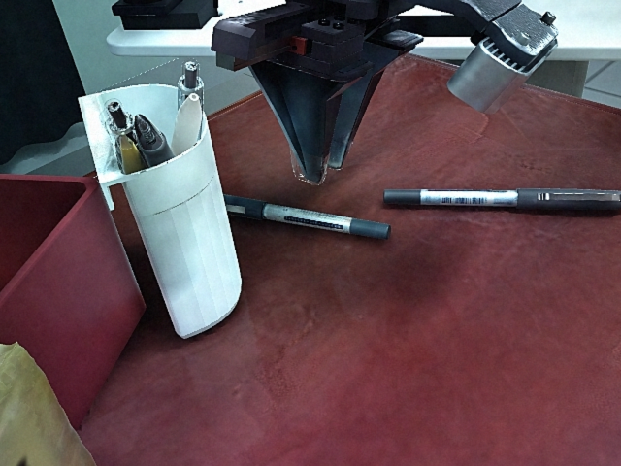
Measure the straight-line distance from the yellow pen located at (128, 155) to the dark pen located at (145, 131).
1.5cm.
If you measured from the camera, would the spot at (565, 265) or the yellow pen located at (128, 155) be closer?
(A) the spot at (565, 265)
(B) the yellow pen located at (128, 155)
(B) the yellow pen located at (128, 155)
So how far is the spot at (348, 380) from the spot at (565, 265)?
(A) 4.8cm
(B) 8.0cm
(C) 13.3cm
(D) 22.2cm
(C) 13.3cm
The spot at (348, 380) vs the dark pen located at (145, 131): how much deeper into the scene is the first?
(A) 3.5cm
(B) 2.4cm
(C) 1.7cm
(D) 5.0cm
(D) 5.0cm
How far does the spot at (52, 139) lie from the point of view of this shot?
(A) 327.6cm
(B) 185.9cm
(B) 185.9cm
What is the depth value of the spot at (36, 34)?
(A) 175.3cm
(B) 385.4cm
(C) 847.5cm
(A) 175.3cm
